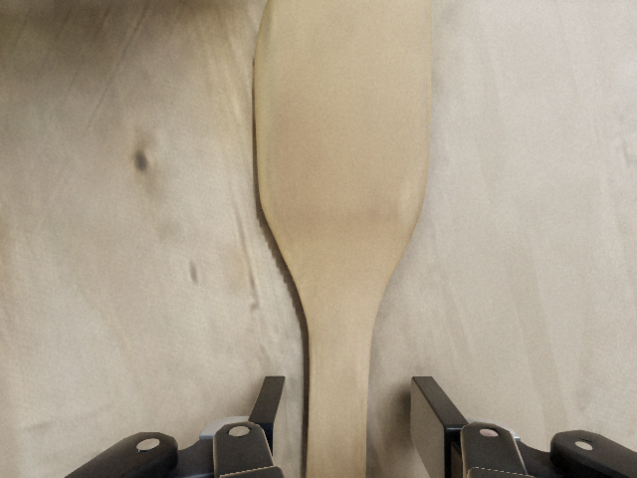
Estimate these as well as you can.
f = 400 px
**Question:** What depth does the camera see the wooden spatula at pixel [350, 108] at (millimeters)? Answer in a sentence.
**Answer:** The depth of the wooden spatula at pixel [350, 108] is 139 millimeters.

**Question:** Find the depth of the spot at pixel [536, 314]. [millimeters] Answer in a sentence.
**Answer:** The range from the camera to the spot at pixel [536, 314] is 144 millimeters.

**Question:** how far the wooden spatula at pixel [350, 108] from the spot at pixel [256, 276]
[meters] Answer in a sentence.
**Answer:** The 3D distance between the wooden spatula at pixel [350, 108] and the spot at pixel [256, 276] comes to 0.07 meters.

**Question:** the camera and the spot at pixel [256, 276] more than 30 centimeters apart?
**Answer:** no

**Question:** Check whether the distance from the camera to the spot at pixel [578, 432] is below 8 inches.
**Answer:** yes

